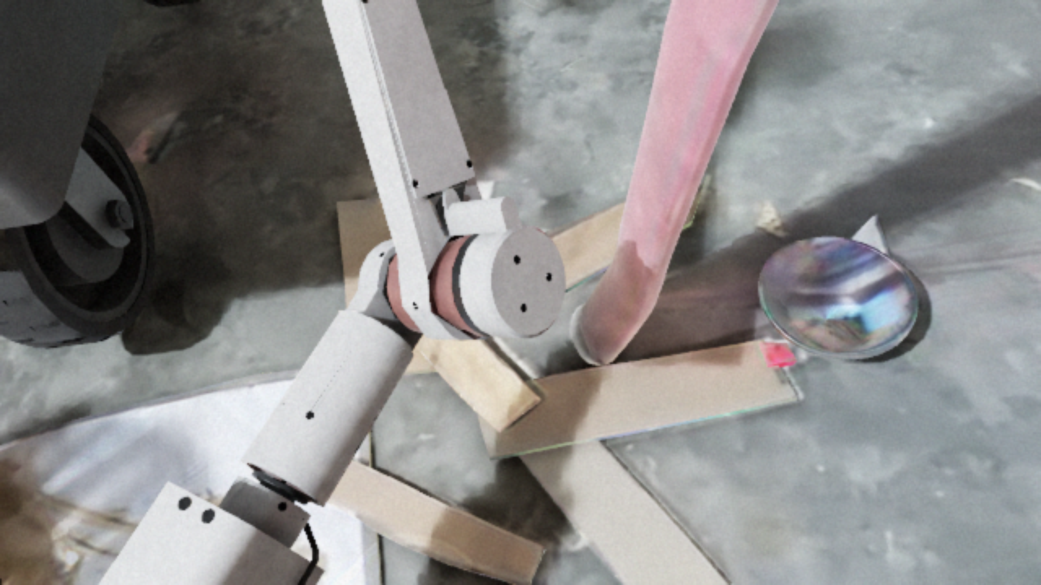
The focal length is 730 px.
<question>Does a 200 millimeters opening suffice to grasp the shiny round dish at (x=805, y=293) across its width? Write 1 for yes and 0 for no.</question>
<answer>1</answer>
<question>What depth would a depth sensor at the camera report for the cardboard strip at (x=578, y=491) in mm?</question>
<answer>458</answer>
<question>distance camera the shiny round dish at (x=805, y=293)
Report lengths in mm.</question>
<answer>515</answer>
<question>whats closer to the camera the pinkish-red scrap at (x=771, y=353) or the long pink strip at (x=679, y=121)</question>
<answer>long pink strip</answer>
